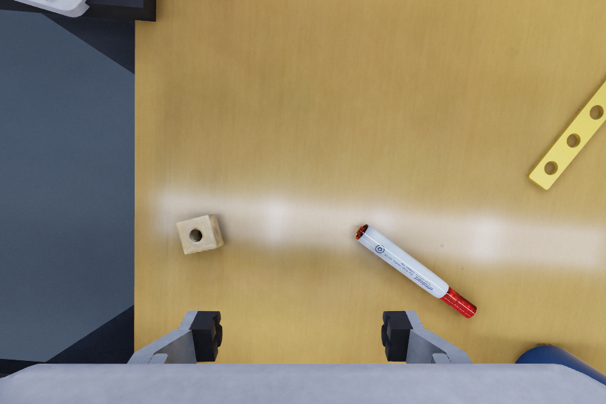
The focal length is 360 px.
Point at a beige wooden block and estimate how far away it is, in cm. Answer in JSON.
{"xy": [205, 227], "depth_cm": 32.0}
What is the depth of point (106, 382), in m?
0.114
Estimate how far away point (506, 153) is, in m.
0.332
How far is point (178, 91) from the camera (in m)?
0.325
